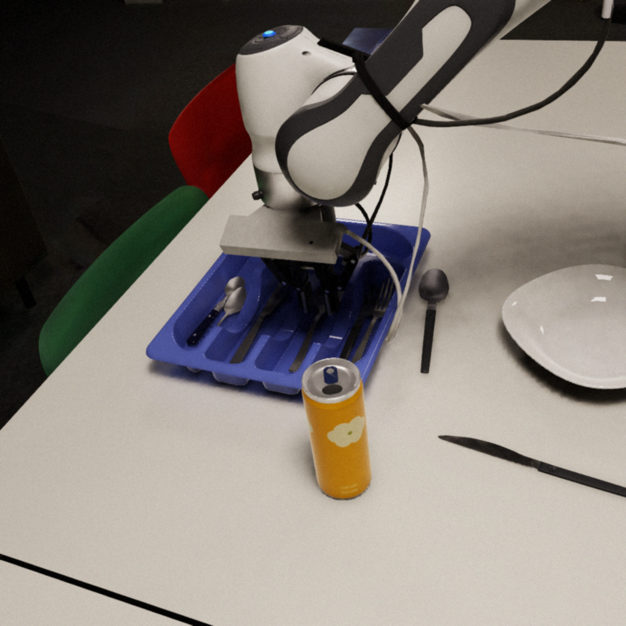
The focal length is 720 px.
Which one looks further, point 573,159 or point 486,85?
point 486,85

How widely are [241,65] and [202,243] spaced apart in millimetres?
474

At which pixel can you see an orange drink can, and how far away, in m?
(331, 381), 0.670 m

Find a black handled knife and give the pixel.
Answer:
(467, 442)

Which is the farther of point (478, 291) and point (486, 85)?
point (486, 85)

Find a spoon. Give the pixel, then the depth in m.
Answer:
(432, 291), 0.987 m

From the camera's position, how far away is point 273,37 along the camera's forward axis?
2.309ft

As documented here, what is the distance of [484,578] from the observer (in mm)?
656

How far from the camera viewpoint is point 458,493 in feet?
2.397

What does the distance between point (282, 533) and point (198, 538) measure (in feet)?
0.276

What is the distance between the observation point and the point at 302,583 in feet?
2.207

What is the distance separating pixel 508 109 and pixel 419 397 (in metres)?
0.796

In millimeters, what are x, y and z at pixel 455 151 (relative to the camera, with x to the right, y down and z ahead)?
(256, -289, 1295)

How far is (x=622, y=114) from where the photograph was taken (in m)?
1.336

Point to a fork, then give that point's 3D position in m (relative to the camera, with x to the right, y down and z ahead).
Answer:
(376,314), at (0.084, 0.002, 0.953)

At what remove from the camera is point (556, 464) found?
0.744 meters

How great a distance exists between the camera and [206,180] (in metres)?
1.547

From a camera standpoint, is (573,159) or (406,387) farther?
(573,159)

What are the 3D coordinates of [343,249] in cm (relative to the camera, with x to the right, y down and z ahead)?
(3.6, -7.5, 85.3)

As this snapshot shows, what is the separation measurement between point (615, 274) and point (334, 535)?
1.629ft

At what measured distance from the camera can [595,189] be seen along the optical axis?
1.145m
